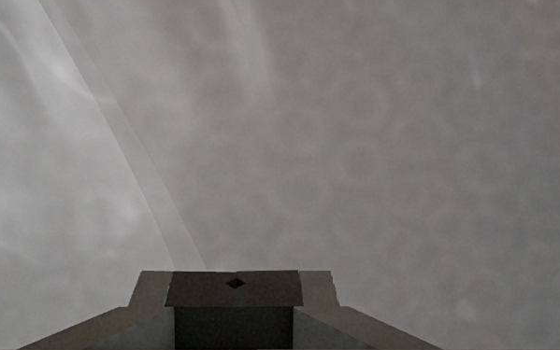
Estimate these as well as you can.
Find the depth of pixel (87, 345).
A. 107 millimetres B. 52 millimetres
A
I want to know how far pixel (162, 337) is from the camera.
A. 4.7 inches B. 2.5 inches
A
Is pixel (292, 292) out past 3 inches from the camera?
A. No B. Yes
B
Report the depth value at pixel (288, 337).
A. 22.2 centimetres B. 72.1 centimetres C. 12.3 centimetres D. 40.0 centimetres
C
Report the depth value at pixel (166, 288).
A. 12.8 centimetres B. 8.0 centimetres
A
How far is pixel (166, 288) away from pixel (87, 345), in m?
0.023 metres
